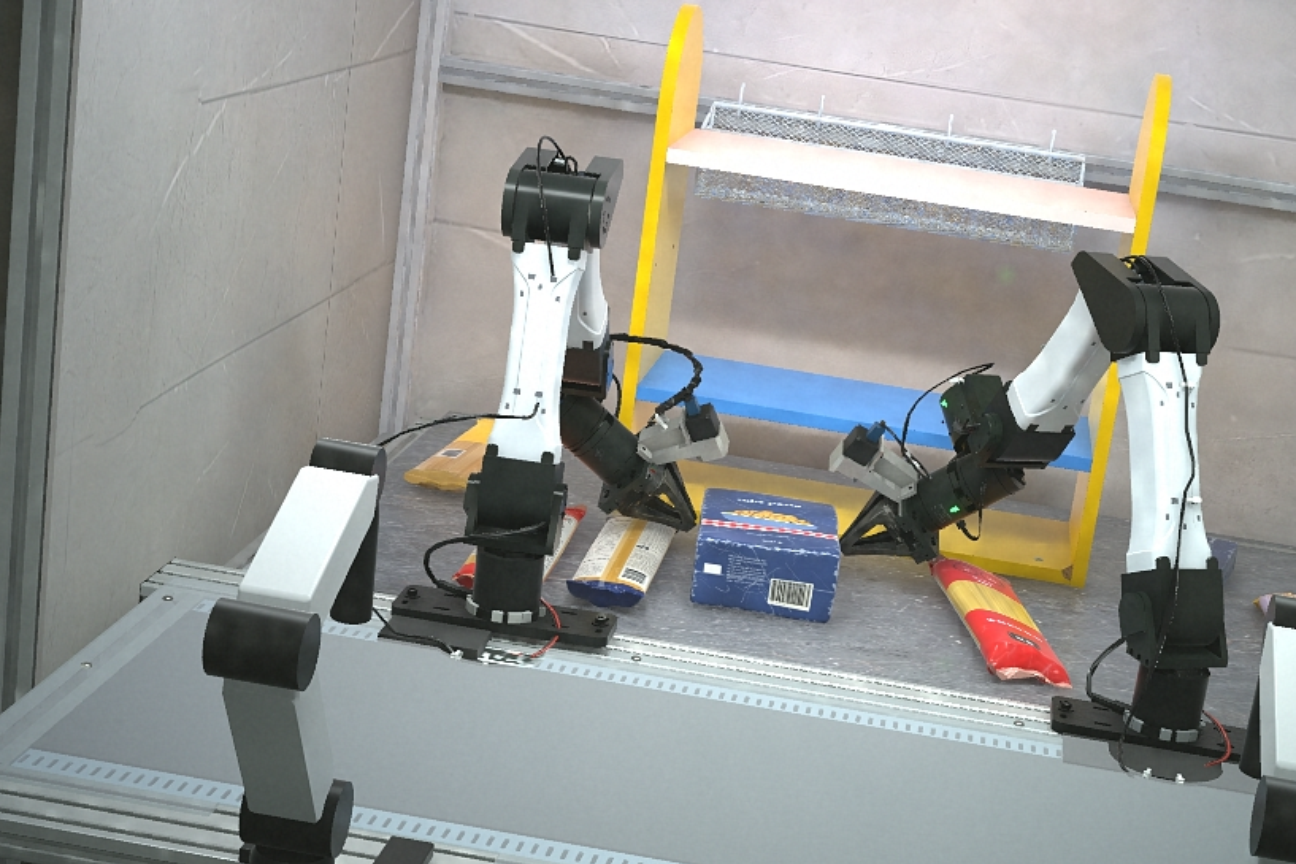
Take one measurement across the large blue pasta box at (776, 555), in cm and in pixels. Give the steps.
Actual span ≈ 14.0 cm
Endpoints: (696, 543), (838, 566)
Apparent span = √((838 - 696)² + (566 - 543)²) = 144 px
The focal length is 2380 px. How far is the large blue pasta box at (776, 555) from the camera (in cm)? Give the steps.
Depth = focal length × actual span / apparent span = 2380 × 14.0 / 144 = 231.4 cm
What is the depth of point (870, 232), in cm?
284.2
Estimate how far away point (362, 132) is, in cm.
264.8
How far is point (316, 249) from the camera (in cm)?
254.3
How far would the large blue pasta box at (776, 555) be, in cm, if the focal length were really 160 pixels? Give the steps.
Depth = focal length × actual span / apparent span = 160 × 14.0 / 144 = 15.6 cm
